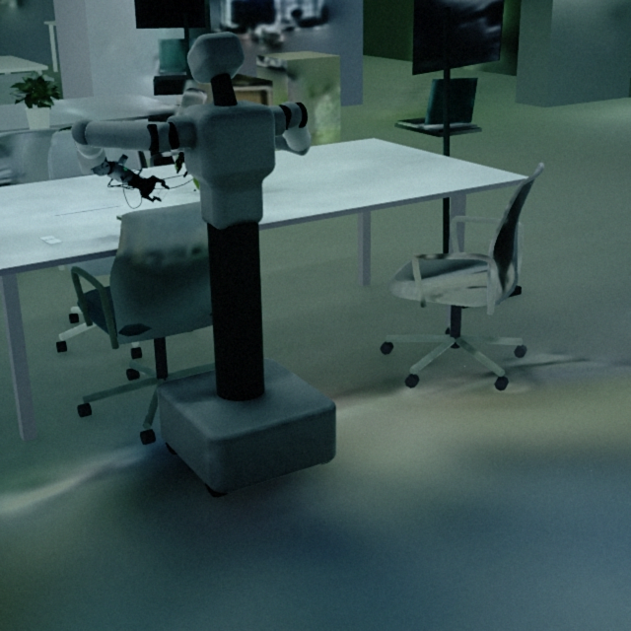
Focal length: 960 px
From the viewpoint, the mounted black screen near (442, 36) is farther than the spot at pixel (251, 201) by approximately 1.70 m.
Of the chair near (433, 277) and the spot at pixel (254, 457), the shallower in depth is the spot at pixel (254, 457).
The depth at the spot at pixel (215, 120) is 2.90 m.
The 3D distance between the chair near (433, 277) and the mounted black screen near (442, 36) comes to 1.46 m.
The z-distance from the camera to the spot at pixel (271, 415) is 3.17 m.
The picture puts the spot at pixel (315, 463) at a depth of 3.25 m.
